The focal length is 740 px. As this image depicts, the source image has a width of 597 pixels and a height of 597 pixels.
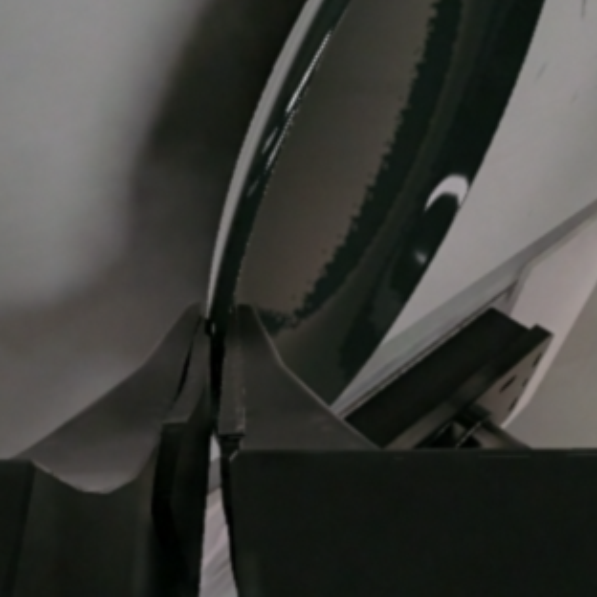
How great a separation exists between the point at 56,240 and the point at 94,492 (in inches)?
3.69

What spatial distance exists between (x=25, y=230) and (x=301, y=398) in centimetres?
6.4

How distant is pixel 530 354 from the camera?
1.282 ft

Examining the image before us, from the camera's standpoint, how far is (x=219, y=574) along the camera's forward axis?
294 millimetres

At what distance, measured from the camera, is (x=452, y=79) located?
0.23 metres

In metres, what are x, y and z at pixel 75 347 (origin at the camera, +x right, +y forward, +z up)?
(-0.049, 0.157, -0.011)

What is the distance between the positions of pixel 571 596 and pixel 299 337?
17.7 centimetres

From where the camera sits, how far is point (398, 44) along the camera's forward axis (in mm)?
178

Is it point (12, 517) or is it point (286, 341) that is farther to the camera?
point (286, 341)

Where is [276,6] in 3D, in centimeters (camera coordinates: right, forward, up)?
(-0.5, 15.3, 5.8)

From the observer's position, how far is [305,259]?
18.9 centimetres

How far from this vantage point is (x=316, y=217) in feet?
0.60

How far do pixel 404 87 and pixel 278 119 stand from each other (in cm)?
9.4

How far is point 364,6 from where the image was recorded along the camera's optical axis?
152 mm

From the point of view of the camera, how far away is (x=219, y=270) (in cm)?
11.8

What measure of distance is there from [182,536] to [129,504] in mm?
35

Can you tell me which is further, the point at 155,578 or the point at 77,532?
the point at 155,578

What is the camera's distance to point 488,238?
0.34m

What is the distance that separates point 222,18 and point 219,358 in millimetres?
64

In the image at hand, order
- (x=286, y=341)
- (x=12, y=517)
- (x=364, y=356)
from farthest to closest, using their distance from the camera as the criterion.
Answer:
(x=364, y=356), (x=286, y=341), (x=12, y=517)

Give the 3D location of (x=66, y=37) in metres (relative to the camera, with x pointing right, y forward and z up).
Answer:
(-0.037, 0.117, 0.041)

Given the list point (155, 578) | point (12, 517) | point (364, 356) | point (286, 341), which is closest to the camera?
point (12, 517)
